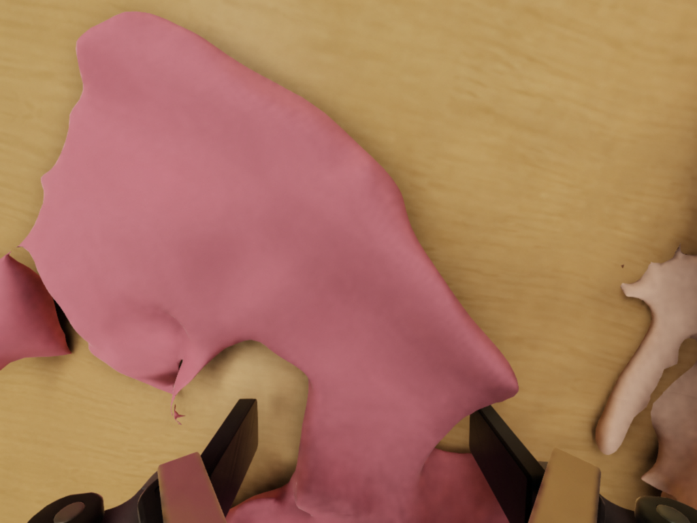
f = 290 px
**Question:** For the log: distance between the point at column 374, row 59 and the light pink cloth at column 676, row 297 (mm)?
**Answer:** 167

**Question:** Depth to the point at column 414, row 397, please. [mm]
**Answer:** 105

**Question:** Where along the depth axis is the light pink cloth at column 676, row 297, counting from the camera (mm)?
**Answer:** 127

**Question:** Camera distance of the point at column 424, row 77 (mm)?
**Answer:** 118

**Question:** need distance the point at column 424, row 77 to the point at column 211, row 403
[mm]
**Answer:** 171

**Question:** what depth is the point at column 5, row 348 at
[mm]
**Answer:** 109

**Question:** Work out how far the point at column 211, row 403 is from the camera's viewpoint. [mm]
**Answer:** 133

